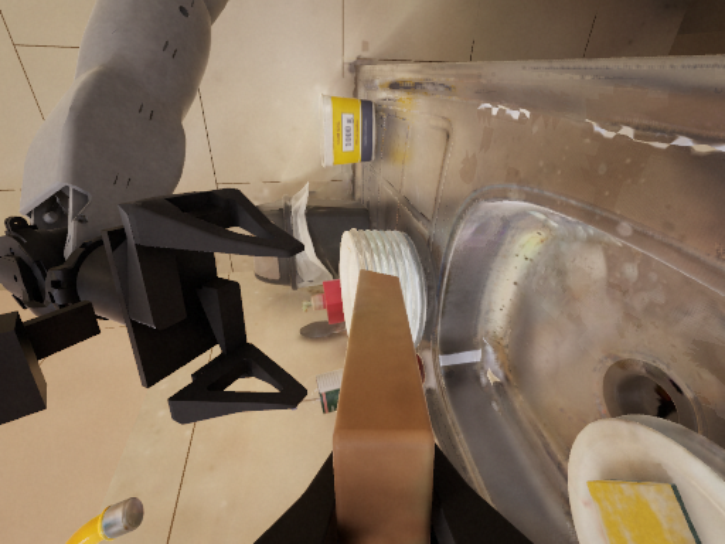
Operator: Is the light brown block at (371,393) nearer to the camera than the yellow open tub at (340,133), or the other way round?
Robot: the light brown block
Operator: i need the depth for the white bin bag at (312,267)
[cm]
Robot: ~86 centimetres
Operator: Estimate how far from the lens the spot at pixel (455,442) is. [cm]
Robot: ~48 centimetres
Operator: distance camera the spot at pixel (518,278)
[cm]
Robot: ~46 centimetres
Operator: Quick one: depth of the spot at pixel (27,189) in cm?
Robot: ~28 centimetres
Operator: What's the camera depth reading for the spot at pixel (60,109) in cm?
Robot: ~27 centimetres
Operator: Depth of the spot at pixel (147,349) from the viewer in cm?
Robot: ~21 centimetres
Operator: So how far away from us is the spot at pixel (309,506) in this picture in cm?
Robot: ~7 centimetres
